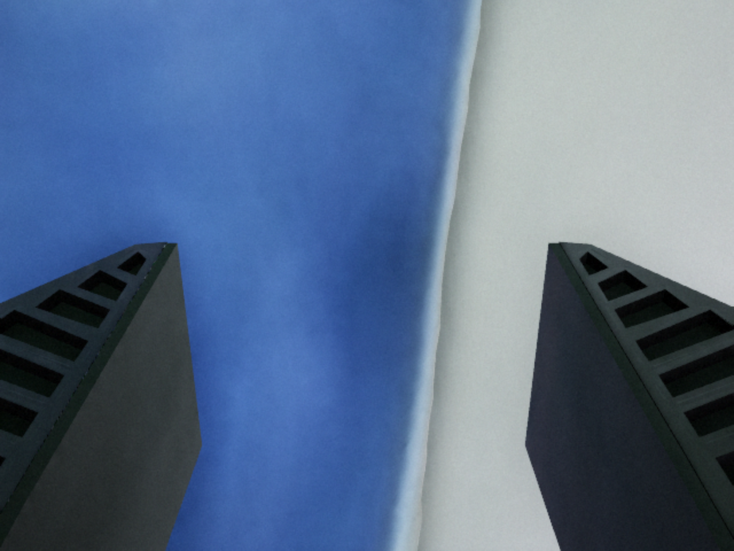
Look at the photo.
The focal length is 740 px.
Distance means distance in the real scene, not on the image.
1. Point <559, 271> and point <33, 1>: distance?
8.6 cm.
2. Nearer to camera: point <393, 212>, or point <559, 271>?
Point <559, 271>.
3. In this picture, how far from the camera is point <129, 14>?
10.6 cm.
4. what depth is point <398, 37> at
10.8 cm.
